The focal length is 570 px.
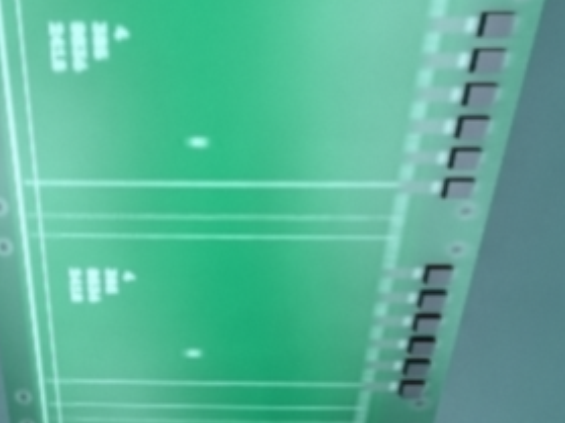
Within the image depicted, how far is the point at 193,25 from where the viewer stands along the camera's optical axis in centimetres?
7.8

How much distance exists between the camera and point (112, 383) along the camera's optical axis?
0.100 meters

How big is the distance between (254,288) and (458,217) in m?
0.034

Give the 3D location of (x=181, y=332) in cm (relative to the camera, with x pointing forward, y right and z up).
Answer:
(9.8, -1.8, -2.1)

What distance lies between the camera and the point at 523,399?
0.157m

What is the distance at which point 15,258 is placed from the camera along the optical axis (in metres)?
0.088

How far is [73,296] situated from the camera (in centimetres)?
9.2

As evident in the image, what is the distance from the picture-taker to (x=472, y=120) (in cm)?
9.0

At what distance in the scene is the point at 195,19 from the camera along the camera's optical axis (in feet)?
0.256

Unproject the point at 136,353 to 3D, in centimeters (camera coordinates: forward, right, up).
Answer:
(9.9, -2.6, -2.5)

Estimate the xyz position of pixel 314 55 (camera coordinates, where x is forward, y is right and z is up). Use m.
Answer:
(0.083, 0.004, 0.022)

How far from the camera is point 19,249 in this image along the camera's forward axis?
0.087m

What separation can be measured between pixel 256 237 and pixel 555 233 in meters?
0.075

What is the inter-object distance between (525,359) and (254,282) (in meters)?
0.085

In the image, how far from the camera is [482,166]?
0.095 meters
